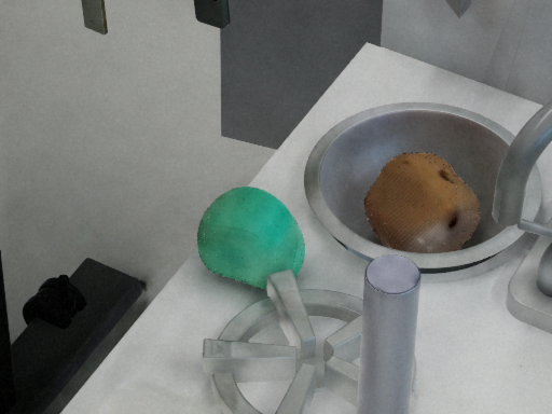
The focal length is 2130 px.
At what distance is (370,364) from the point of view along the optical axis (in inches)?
38.44

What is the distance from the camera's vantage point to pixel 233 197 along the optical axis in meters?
1.416

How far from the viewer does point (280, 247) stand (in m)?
1.399

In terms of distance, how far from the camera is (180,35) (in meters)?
2.308

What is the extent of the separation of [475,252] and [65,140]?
839 millimetres

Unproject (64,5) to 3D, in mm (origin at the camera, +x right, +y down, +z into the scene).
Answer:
(-233, -221, 2341)

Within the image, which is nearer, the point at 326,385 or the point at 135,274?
the point at 326,385

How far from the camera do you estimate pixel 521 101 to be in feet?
5.119

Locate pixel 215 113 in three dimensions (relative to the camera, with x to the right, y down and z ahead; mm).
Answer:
(-63, -97, 2219)

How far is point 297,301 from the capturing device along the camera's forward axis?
138.4cm

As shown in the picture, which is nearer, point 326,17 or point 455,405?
point 455,405

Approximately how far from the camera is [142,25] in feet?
7.609

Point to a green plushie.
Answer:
[240,232]

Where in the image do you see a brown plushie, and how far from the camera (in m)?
[438,214], 1.464 m

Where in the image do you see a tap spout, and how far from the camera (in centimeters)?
(534, 129), 130.9 centimeters

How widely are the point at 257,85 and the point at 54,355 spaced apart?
1.063 feet

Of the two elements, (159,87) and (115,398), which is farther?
(159,87)

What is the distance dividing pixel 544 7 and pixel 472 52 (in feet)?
0.268

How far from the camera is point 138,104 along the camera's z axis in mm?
2228

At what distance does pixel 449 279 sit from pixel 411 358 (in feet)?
1.508
